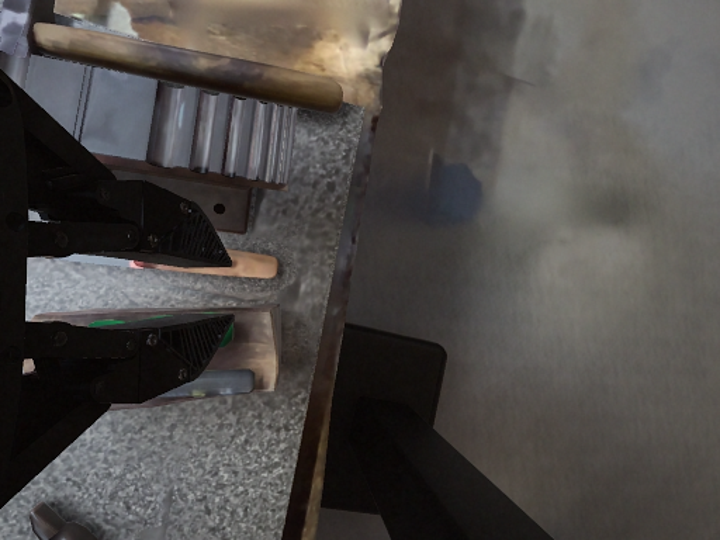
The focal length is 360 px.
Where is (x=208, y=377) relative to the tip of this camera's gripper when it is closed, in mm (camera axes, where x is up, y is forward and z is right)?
(-66, 65, -28)

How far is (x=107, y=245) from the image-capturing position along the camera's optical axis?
10.5 cm

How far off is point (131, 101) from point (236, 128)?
67 mm

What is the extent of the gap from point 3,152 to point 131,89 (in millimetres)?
221

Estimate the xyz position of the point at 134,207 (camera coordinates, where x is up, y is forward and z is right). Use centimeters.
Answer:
(2.0, 11.6, -7.3)

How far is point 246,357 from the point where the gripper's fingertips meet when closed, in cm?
10.5

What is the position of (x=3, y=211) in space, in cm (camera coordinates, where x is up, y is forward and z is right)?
(1.0, 6.3, -6.3)

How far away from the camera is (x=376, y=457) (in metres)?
0.848

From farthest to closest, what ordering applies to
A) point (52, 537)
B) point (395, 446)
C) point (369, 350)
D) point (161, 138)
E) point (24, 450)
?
1. point (369, 350)
2. point (395, 446)
3. point (52, 537)
4. point (161, 138)
5. point (24, 450)

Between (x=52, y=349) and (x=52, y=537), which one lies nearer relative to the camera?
(x=52, y=349)

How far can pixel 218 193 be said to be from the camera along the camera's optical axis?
34.6cm

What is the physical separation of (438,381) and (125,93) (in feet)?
3.798

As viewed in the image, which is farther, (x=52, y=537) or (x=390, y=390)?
(x=390, y=390)

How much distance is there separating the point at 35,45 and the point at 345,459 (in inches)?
45.35

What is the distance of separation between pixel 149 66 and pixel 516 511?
0.784 m

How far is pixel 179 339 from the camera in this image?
0.461 feet

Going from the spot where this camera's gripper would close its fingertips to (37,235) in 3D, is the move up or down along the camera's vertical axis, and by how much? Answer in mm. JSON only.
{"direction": "up", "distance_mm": 19}

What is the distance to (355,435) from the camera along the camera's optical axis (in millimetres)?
1063

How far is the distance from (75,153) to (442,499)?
65.0 cm

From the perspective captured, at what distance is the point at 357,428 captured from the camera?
1.054 m

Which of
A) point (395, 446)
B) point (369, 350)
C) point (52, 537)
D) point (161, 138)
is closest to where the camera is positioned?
point (161, 138)

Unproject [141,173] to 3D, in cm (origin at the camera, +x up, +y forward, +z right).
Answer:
(8.9, 33.1, -20.3)

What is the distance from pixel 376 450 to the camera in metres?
0.860

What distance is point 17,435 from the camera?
0.087 m

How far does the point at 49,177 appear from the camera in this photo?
96 millimetres

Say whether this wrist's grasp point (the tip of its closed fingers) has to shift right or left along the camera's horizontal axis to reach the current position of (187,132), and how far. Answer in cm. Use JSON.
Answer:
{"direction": "left", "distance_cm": 3.7}

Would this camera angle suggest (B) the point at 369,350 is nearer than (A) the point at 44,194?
No
